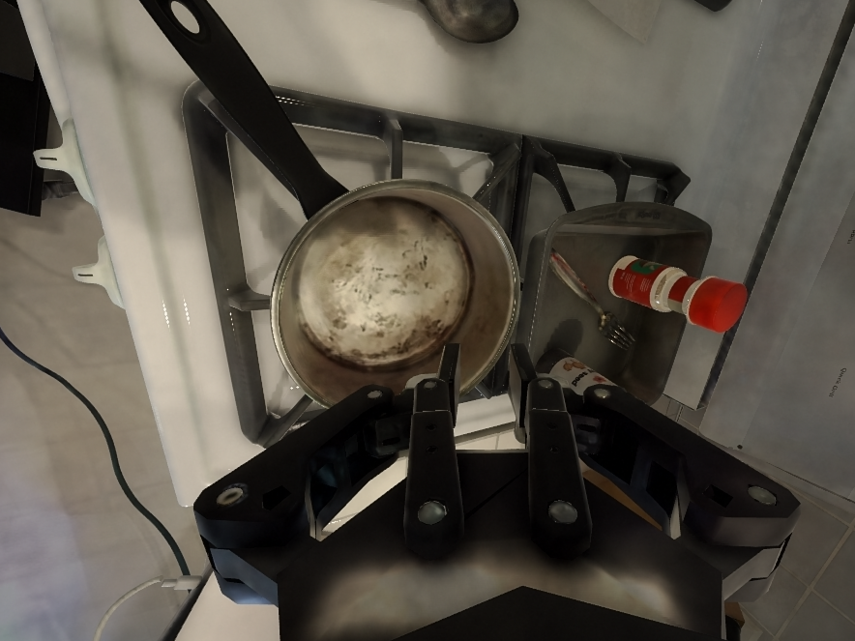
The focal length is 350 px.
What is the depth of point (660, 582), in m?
0.063
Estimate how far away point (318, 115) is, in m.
0.227
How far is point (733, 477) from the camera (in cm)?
8.2
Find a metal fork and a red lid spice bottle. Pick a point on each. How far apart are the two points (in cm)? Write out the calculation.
Metal fork: at (563, 274), depth ~ 33.8 cm
Red lid spice bottle: at (655, 280), depth ~ 32.9 cm
Difference in the image plane ~ 8.5 cm
Depth difference = 33.8 - 32.9 = 0.9 cm
Distance = sqrt(difference in the image plane**2 + depth difference**2) = sqrt(8.5**2 + 0.9**2) = 8.5 cm
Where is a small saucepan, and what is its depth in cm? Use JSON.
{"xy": [353, 320], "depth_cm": 26.3}
